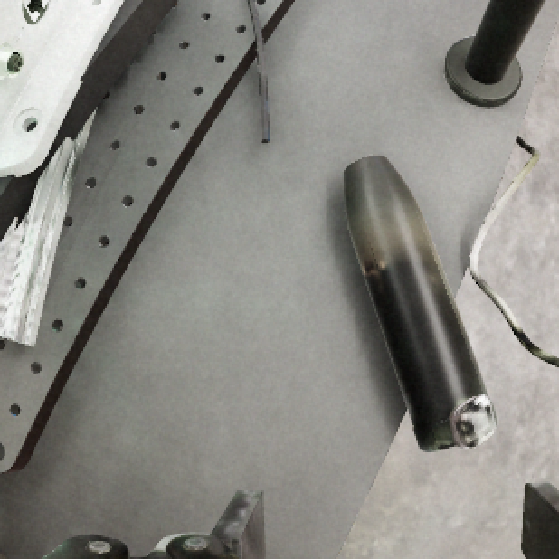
the dark cylinder at 462,397_width (cm): 3.8
depth reading for the dark cylinder at 462,397 (cm): 24.9
